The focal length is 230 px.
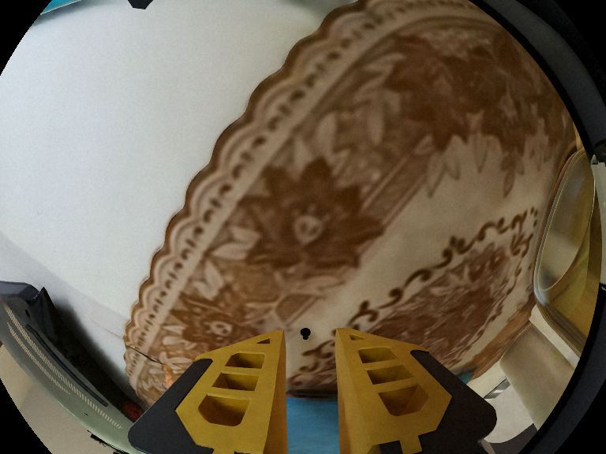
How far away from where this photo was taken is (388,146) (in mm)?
72

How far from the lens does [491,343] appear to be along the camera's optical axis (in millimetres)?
132

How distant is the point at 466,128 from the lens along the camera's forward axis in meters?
0.07

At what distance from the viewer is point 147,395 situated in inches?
4.70

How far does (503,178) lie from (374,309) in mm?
88

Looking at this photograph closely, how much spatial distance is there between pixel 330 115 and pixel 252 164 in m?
0.03

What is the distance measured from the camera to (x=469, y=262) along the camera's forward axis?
3.70 inches

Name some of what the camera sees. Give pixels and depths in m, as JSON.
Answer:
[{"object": "black laptop", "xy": [114, 411], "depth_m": 0.097}]

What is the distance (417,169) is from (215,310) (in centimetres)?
9.7

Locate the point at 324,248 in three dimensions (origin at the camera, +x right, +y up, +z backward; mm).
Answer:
(8, -8, -83)

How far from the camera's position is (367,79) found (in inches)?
2.47

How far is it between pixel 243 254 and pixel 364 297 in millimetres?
53

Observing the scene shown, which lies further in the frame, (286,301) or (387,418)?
(286,301)

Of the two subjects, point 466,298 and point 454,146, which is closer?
point 454,146

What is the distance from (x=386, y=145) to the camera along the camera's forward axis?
0.234 feet

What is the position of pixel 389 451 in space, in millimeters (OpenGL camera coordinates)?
(14, -37, -24)

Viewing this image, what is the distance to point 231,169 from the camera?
0.07m

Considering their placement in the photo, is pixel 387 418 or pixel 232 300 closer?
pixel 387 418
